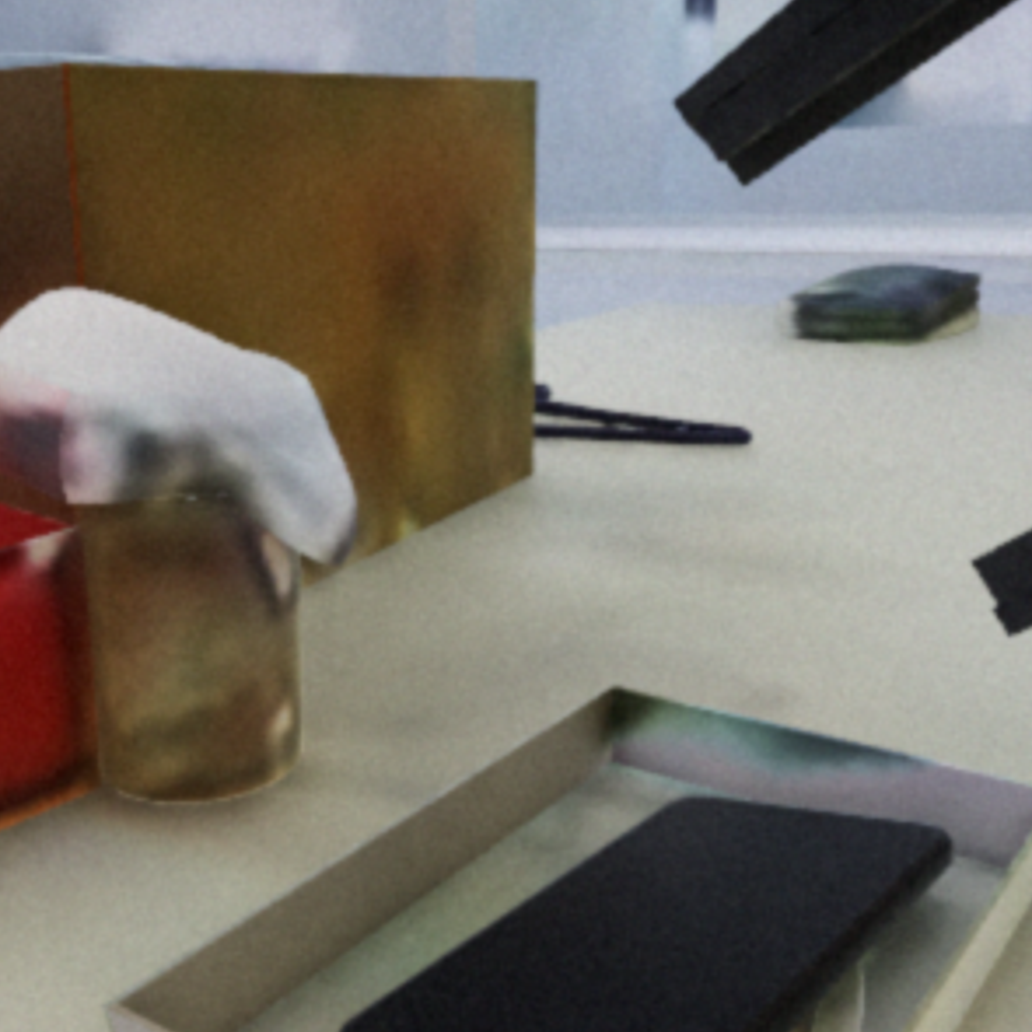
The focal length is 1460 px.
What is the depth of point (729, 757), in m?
0.459
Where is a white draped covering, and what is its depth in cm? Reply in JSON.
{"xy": [40, 386], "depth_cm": 43.8}
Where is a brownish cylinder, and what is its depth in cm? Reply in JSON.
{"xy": [173, 680], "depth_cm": 45.2}
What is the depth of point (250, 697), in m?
0.463
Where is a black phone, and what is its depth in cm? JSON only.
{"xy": [662, 1016], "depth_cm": 31.2}
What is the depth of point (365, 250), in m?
0.708
